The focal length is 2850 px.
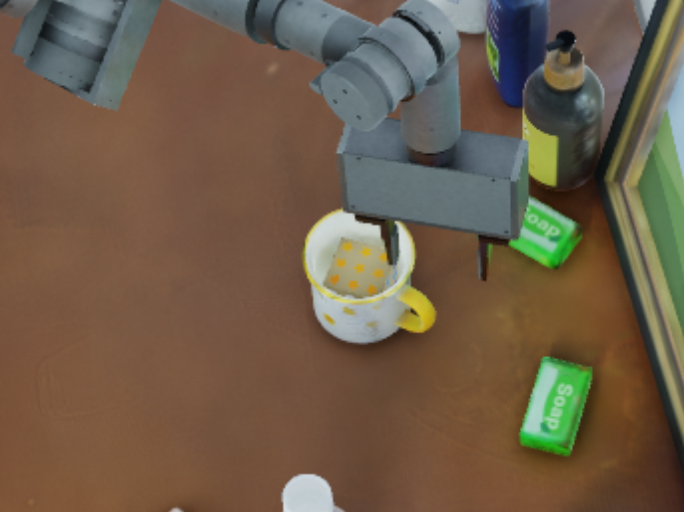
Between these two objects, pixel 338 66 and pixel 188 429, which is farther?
pixel 188 429

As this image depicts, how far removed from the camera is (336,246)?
2560mm

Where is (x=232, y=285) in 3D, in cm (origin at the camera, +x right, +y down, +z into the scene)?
(-10.0, 2.7, 259.5)

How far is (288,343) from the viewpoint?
2563 millimetres

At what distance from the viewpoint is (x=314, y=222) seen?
8.613ft

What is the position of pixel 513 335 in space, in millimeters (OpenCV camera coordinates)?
(154, 72, 2557)

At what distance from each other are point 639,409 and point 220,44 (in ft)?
1.806

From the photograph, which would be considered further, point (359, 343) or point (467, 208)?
point (359, 343)

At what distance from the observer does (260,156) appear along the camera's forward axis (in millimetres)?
2663

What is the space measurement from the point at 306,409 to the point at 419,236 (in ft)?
0.668

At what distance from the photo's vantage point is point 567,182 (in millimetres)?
2610

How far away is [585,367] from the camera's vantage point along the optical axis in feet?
8.245

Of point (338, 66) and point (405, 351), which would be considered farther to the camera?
point (405, 351)

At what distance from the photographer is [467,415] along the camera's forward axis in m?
2.519

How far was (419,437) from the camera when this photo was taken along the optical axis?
98.83 inches

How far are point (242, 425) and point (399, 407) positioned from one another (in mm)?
141

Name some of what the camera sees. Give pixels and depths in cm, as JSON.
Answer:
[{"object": "small green package", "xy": [545, 405], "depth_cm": 249.6}, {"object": "dark bottle", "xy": [553, 148], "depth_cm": 256.1}]

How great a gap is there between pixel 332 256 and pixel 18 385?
0.304 metres
